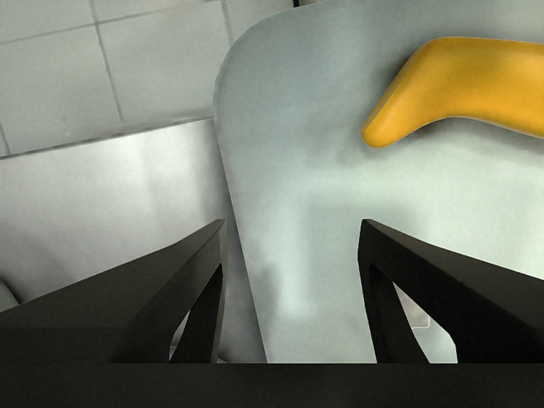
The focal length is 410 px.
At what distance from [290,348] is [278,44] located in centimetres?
12.9

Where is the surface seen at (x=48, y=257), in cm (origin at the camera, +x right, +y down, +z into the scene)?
(-11.3, 2.7, 20.6)

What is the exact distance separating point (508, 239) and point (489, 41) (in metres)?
0.082

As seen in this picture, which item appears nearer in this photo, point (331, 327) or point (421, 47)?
point (421, 47)

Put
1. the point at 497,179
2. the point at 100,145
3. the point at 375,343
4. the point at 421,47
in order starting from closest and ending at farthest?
the point at 375,343
the point at 421,47
the point at 497,179
the point at 100,145

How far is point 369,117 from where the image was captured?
0.152m

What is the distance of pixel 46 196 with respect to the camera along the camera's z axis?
198 millimetres

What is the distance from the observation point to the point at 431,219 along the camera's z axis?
16.9 centimetres

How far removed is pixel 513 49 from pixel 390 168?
0.187ft

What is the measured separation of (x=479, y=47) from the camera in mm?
136

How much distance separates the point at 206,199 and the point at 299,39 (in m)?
0.086

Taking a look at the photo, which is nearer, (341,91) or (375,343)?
(375,343)

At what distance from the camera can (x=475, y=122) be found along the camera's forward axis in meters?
0.160

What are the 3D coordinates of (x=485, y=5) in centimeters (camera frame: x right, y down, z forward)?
(7.8, -7.3, 14.9)

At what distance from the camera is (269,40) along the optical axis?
0.152 meters

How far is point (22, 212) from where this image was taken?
20.0 centimetres

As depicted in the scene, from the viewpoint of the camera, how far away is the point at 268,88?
157 millimetres

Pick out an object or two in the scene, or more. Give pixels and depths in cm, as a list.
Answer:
- knife [457,69]: 13.7 cm
